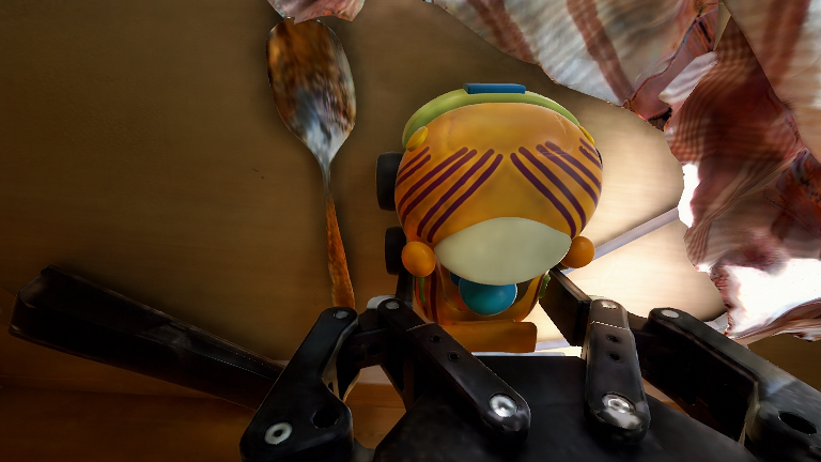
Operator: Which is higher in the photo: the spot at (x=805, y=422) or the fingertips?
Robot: In the photo, the fingertips appear higher than the spot at (x=805, y=422).
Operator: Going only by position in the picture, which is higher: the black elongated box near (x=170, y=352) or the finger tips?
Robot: In the picture, the finger tips appear higher than the black elongated box near (x=170, y=352).
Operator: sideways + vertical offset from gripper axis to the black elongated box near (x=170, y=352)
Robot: 21.6 cm left and 8.2 cm down, then it's aligned.
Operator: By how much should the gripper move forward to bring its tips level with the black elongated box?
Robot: 3.9 cm forward.
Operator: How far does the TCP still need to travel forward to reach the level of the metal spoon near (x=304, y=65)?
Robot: 0.7 cm from the fingertips.
